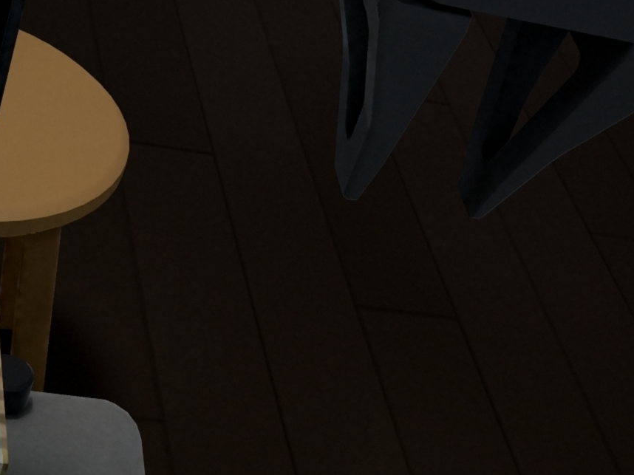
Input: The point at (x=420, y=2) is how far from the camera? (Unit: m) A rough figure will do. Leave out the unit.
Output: 0.3
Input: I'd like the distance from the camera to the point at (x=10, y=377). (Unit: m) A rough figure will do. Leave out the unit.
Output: 1.2
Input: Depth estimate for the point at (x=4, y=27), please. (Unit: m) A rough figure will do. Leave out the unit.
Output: 0.8
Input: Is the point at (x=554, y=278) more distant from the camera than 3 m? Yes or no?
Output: No
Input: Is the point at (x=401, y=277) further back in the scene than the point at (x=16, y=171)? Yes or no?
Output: Yes
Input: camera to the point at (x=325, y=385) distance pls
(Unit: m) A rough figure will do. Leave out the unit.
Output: 1.7
